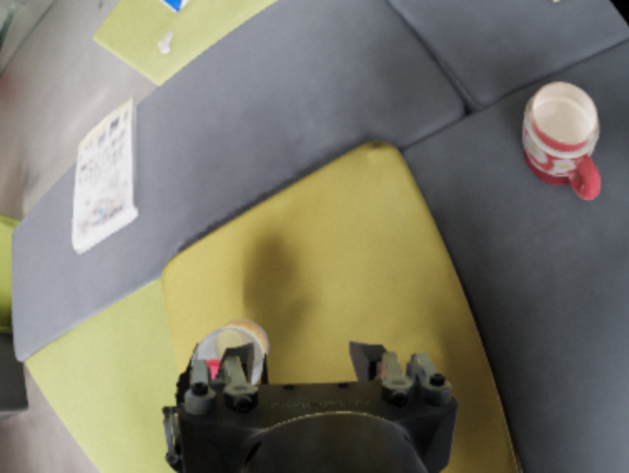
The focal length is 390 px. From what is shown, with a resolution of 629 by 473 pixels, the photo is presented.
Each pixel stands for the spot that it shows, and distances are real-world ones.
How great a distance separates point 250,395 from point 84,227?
88.4 centimetres

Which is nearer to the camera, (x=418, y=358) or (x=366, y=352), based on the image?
(x=418, y=358)

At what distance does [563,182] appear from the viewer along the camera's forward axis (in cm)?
42.1

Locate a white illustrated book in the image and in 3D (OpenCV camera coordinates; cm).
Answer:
[105, 157], at (-50.4, -19.8, 84.0)

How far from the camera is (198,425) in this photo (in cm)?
10.2

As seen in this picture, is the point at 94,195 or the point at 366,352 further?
the point at 94,195

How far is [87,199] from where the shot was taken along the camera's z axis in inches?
32.98

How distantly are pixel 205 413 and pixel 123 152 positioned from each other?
843 millimetres

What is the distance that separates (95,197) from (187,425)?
2.878ft

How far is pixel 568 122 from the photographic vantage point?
16.32 inches

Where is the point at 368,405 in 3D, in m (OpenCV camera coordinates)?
(0.019, 0.055, 0.119)

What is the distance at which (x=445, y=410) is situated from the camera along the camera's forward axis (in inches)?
4.39

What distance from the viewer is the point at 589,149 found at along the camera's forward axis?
344 millimetres

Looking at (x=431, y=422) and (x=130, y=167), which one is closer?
(x=431, y=422)

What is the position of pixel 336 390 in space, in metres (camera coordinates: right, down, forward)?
(0.009, 0.055, 0.132)

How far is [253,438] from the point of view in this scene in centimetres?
9.2

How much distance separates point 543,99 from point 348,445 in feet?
1.49

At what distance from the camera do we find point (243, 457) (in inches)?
3.55
